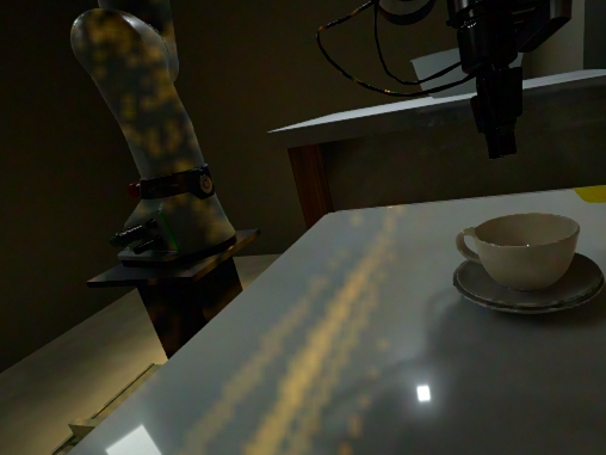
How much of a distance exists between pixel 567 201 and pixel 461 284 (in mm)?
390

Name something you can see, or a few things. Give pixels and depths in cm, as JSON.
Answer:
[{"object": "cup", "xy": [544, 253], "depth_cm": 33.7}]

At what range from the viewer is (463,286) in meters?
0.40

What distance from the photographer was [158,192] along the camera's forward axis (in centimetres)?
73.6

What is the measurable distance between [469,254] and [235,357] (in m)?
0.29

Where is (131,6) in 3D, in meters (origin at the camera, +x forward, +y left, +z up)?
(0.717, 0.261, 0.350)

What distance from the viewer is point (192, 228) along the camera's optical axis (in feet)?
2.46

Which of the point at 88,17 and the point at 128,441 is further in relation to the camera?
the point at 88,17

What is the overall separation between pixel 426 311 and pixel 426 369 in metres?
0.10

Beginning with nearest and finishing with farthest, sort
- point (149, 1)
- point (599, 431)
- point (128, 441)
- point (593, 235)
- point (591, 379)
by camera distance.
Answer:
point (599, 431)
point (591, 379)
point (128, 441)
point (593, 235)
point (149, 1)

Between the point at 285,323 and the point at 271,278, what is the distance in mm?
149

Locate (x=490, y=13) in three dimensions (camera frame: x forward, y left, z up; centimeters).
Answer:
(49.7, -25.2, 27.6)

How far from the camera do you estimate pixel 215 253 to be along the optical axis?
0.76 meters

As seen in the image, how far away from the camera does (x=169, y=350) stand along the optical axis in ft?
2.77

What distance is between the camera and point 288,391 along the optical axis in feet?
1.17

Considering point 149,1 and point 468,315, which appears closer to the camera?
point 468,315

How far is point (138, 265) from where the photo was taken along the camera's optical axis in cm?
79.4

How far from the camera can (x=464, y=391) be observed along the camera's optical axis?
29.4 centimetres
